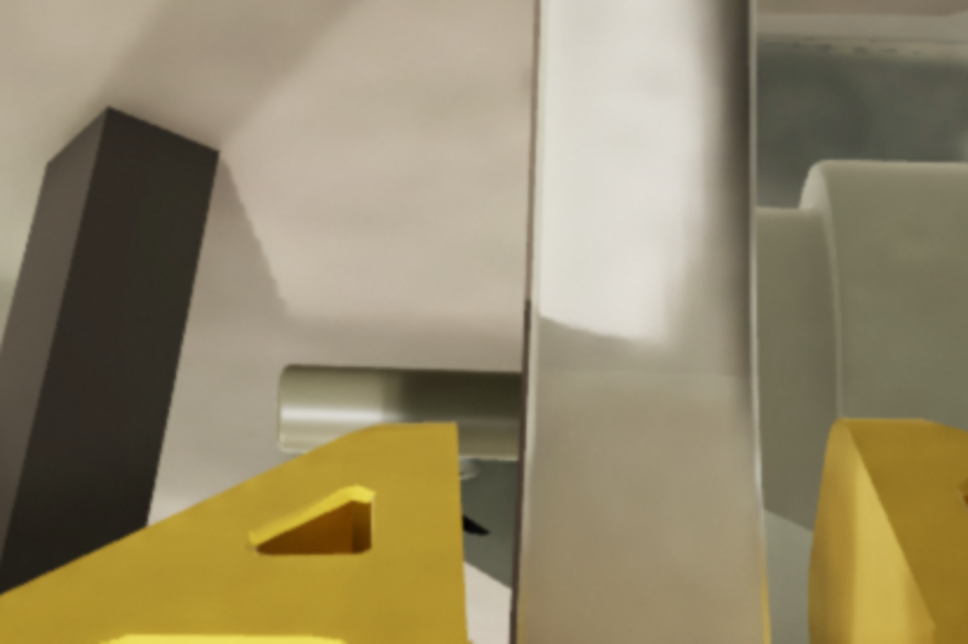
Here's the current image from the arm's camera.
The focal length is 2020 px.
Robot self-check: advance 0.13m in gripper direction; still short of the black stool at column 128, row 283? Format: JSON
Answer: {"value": true}
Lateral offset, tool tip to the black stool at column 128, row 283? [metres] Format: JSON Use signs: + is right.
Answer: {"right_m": -0.066}
